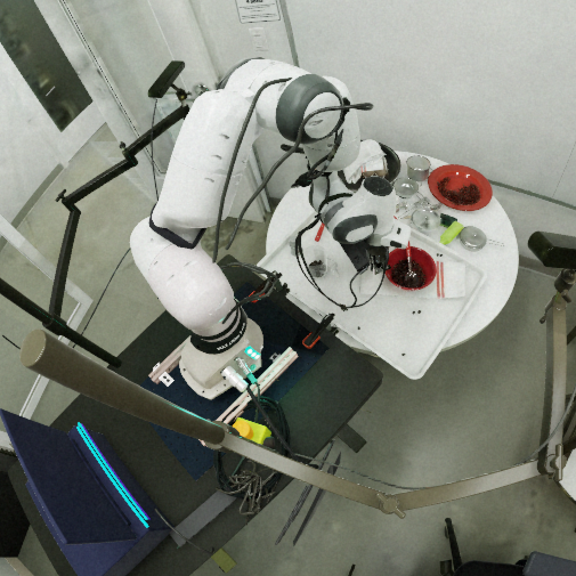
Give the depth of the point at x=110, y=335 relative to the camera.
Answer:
It's about 7.0 feet away.
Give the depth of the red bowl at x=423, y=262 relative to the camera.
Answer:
It's about 3.7 feet away.
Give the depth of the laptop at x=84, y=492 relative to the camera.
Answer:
It's about 2.0 feet away.
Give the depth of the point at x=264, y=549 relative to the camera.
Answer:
It's about 4.5 feet away.
